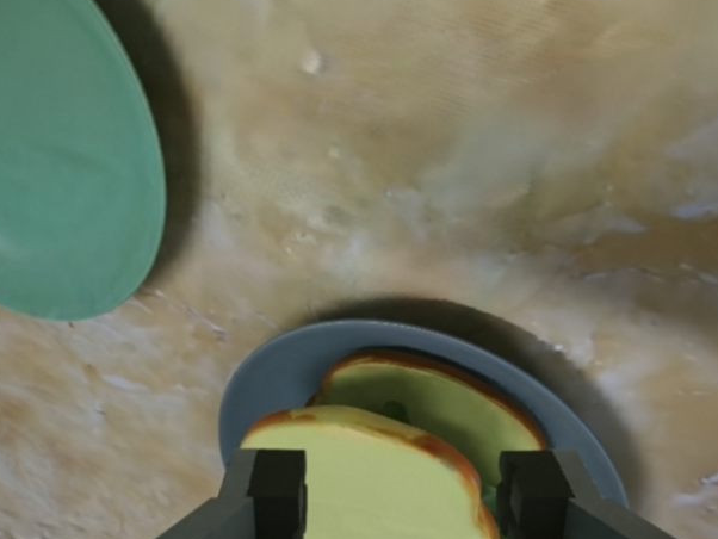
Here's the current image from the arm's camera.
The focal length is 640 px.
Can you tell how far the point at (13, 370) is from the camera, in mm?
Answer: 367
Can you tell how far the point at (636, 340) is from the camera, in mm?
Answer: 223
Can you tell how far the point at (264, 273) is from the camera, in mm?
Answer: 267
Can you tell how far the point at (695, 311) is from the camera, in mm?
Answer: 211
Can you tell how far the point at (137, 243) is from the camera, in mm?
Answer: 267
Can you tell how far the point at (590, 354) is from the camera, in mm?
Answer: 232
